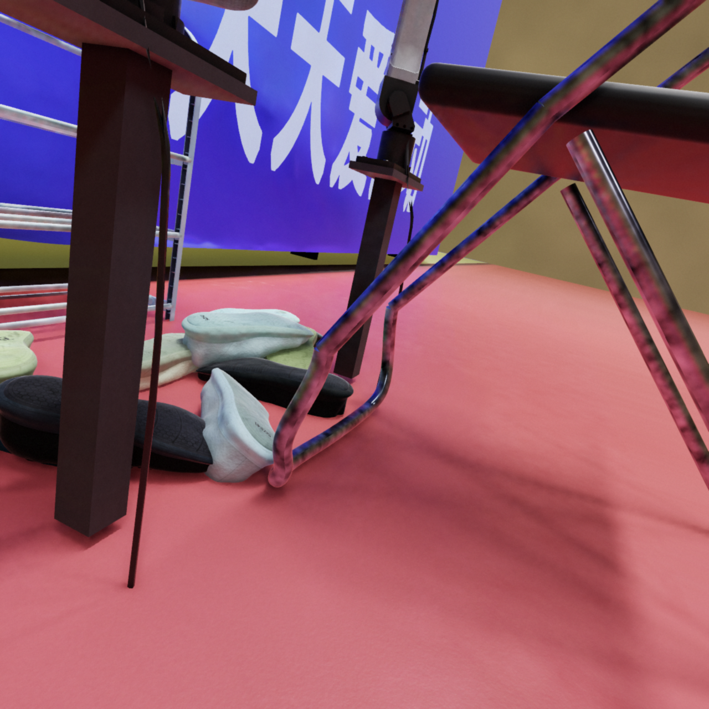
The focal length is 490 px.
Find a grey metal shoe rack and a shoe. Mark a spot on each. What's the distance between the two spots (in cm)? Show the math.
Grey metal shoe rack: pixel (179, 240), depth ≈ 111.9 cm
Shoe: pixel (230, 429), depth ≈ 57.0 cm
Offset in the image plane ≈ 42.8 cm
Depth offset = 111.9 - 57.0 = 54.9 cm
Distance = √(offset in the image plane² + depth offset²) = √(42.8² + 54.9²) = 69.6 cm
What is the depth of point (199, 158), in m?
1.537
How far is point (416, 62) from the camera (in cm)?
84.5
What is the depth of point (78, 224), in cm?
37.4
